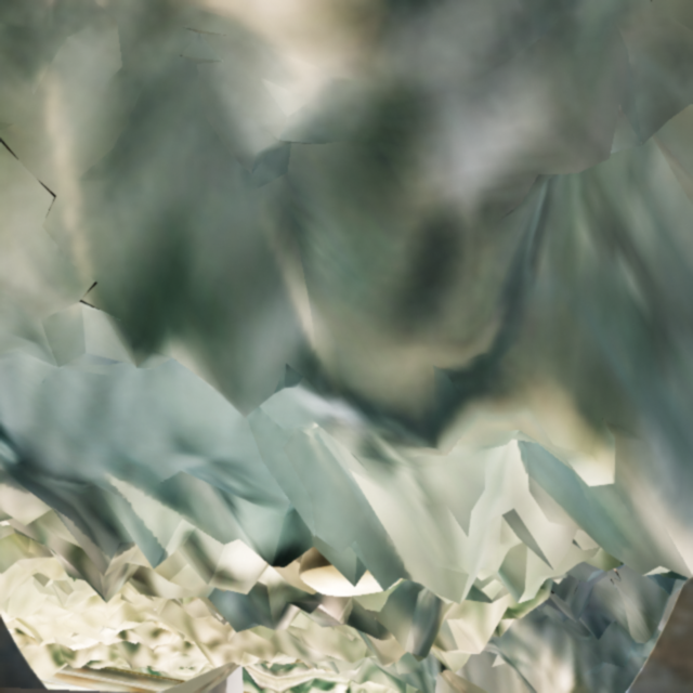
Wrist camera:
distance from camera to the spot at pixel (153, 370): 5.4 inches
distance from camera to the spot at pixel (475, 688): 5.0 inches
distance from camera to the spot at pixel (378, 261): 4.0 inches
distance from camera to the spot at pixel (262, 143): 4.0 inches
distance from camera to the spot at pixel (288, 671): 23.4 inches
distance from camera to the spot at pixel (676, 160): 4.5 inches
depth to the spot at pixel (655, 272): 4.5 inches
dist the spot at pixel (378, 261) to the spot at pixel (262, 143): 0.9 inches
